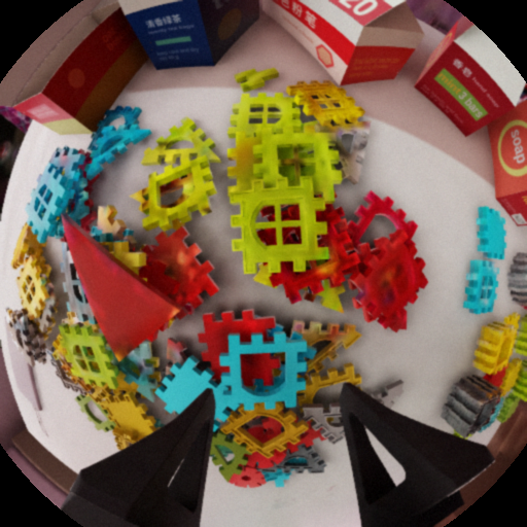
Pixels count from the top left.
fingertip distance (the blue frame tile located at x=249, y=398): 3.2 cm
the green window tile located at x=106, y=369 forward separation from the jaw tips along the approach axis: 1.8 cm
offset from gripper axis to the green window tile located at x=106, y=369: Left by 11.9 cm, down by 1.4 cm
